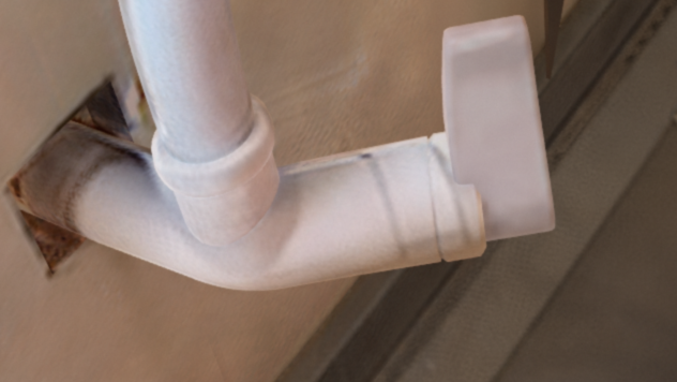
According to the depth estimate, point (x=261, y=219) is 289 millimetres from the camera.
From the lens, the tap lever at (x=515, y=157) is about 283 millimetres away.
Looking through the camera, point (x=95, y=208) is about 305 millimetres away.
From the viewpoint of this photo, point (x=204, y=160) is 270 millimetres away.
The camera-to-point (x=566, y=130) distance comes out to 545 millimetres.
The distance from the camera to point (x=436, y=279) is 500 millimetres.
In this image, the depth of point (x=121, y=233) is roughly 303 millimetres.
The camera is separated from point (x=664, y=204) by 524 millimetres.
